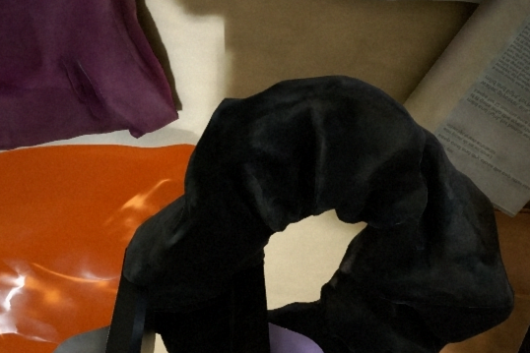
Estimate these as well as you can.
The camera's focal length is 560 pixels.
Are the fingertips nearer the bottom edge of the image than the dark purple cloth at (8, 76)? Yes.
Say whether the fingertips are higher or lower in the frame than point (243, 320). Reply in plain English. The fingertips are higher in the frame.
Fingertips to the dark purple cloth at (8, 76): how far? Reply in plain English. Approximately 11.3 cm.
